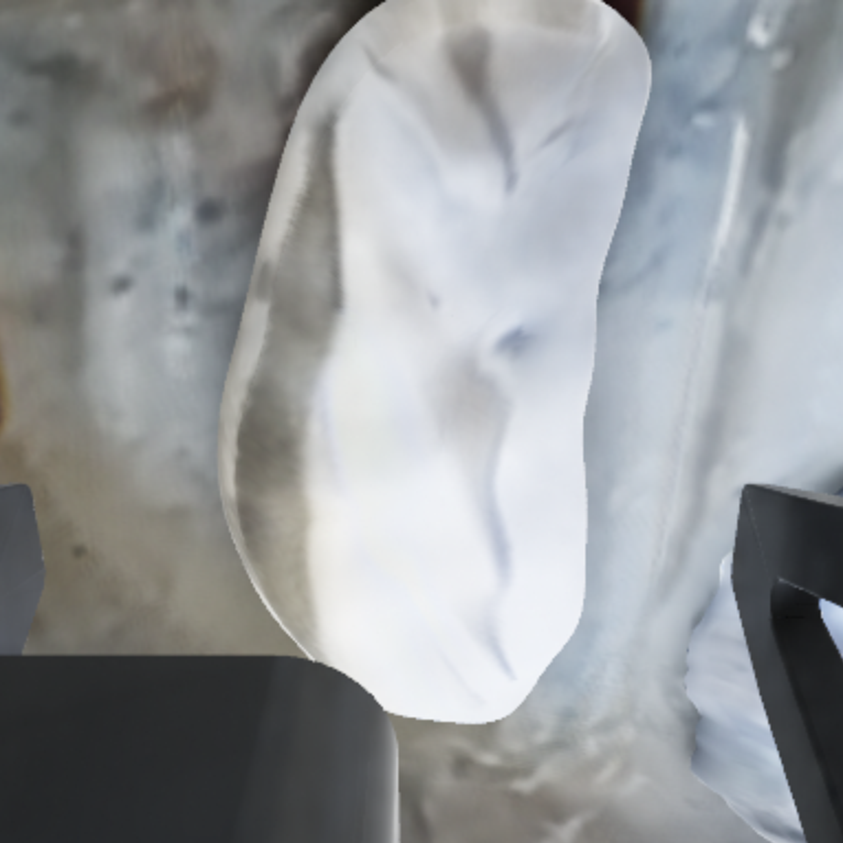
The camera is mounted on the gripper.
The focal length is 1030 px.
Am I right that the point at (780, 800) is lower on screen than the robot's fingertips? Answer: Yes.
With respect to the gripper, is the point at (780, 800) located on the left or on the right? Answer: Right.
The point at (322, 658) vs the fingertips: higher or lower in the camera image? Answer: Lower.
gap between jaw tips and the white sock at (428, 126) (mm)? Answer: 53 millimetres.
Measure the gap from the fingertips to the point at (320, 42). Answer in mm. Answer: 74 millimetres.
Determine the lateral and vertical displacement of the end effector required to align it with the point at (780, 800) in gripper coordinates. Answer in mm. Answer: 66 millimetres to the right, 66 millimetres down.
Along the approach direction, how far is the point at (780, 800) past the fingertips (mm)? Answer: 23 millimetres.
